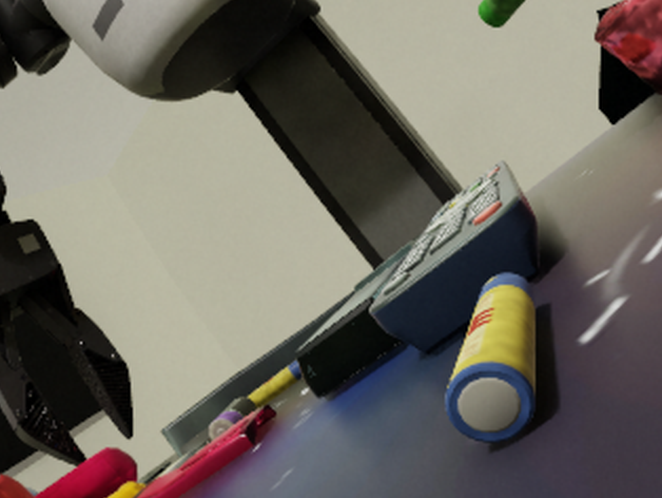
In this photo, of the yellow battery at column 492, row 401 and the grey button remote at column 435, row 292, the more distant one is the grey button remote.
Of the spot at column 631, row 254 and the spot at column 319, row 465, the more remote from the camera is the spot at column 319, row 465.
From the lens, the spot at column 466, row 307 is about 4.6 inches away.
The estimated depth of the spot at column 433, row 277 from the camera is 4.7 inches.
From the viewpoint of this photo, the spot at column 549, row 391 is 2.4 inches away.
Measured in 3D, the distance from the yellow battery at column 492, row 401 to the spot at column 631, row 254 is 1.7 inches.
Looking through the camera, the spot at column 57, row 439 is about 12.1 inches away.
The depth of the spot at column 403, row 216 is 25.4 inches.
